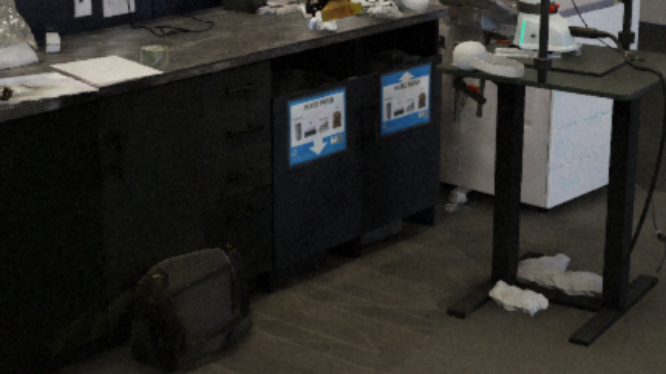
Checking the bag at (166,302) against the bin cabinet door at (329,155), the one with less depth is the bag.
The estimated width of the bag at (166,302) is 1.3 feet.
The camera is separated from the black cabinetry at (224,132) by 14.7 feet.
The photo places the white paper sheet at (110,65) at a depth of 14.0 feet.
